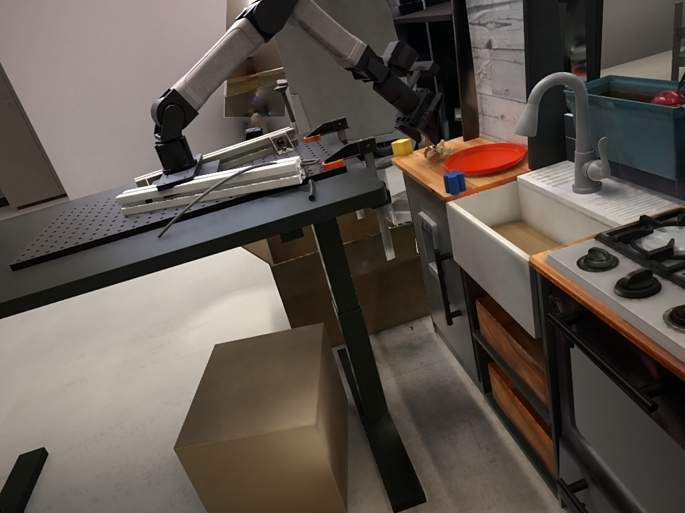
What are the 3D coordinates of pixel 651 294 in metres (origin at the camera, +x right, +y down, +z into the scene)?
(0.364, 0.045, 0.604)

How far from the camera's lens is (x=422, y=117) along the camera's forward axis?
1.21 m

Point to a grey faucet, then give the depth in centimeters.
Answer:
[572, 81], 85.6 centimeters

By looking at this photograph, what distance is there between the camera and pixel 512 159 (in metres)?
1.17

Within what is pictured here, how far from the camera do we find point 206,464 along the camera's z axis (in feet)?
3.48

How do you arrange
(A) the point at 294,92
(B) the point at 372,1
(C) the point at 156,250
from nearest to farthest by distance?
(C) the point at 156,250, (B) the point at 372,1, (A) the point at 294,92

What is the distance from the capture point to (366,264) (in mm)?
1581

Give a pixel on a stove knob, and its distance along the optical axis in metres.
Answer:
(651,286), 0.608 metres

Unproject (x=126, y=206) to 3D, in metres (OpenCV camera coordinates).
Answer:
(-0.414, -0.096, 0.987)

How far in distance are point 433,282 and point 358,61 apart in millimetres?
643

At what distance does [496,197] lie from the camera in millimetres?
1101

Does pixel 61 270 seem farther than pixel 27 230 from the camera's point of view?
No

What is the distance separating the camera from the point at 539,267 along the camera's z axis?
2.472ft

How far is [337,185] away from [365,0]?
1.14 m

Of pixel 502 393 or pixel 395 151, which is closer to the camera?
pixel 502 393

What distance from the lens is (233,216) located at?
0.87 meters

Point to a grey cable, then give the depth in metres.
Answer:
[216, 186], 0.869 metres

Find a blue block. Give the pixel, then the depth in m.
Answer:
(451,184), 1.068 m

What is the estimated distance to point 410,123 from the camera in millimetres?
1221

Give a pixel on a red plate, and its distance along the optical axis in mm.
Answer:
(497,157), 1204 mm

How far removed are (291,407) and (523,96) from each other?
840mm

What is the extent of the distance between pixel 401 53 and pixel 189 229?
0.65m
